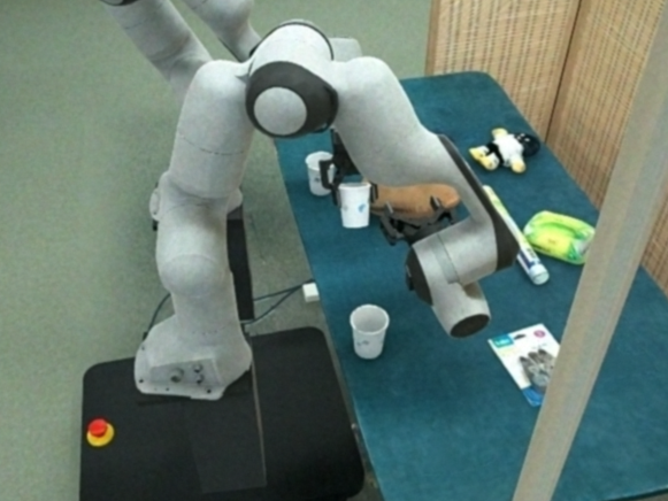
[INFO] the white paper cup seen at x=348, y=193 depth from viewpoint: 1.50 metres
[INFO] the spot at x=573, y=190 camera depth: 1.80 metres
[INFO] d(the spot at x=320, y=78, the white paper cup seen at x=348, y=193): 0.59 metres
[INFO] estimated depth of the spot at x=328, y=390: 2.04 metres
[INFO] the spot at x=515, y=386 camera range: 1.36 metres
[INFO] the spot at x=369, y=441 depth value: 1.28 metres
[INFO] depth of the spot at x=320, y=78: 0.92 metres
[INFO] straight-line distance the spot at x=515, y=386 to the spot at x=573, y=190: 0.65 metres
